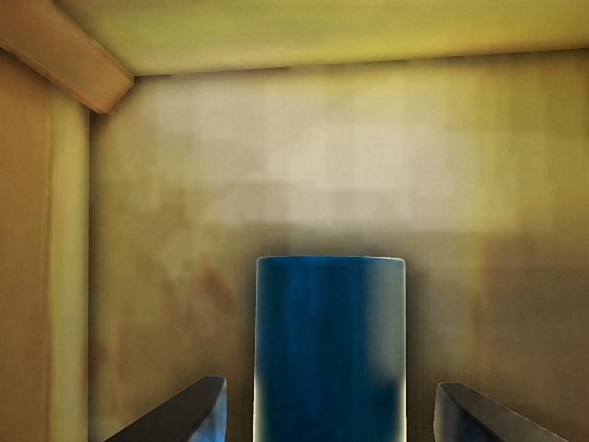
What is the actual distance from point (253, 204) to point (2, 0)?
64 millimetres

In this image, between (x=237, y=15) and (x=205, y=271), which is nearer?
(x=237, y=15)

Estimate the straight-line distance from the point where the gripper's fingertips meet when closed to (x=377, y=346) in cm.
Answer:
1.6

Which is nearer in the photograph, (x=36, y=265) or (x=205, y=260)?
(x=36, y=265)

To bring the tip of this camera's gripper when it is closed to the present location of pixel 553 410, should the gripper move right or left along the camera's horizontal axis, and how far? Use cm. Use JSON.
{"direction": "right", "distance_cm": 4.8}

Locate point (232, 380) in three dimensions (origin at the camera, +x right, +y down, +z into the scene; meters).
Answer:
(-0.014, 0.035, 0.130)

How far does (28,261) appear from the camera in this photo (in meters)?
0.11

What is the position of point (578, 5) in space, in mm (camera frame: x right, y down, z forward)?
(53, -41, 110)

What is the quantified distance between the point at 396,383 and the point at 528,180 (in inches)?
2.22

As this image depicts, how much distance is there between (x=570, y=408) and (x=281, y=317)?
0.222ft

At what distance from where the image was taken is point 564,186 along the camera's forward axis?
12.9 cm

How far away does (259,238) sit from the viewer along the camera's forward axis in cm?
13.3

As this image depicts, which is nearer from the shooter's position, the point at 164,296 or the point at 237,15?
the point at 237,15

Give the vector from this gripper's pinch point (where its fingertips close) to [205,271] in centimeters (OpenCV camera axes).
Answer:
(-2.7, -2.3, 2.5)

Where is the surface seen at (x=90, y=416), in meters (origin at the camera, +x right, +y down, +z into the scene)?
(-0.046, 0.044, 0.132)

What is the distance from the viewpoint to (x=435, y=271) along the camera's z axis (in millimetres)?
129

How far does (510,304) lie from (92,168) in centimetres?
9.9

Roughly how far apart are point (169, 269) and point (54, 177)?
32 millimetres

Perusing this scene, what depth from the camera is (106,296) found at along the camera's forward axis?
13.4 cm

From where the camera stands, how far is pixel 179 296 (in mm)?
133

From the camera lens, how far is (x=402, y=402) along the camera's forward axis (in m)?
0.11

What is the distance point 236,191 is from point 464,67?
2.33 inches

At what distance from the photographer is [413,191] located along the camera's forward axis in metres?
0.13

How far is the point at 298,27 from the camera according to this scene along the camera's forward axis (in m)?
0.12
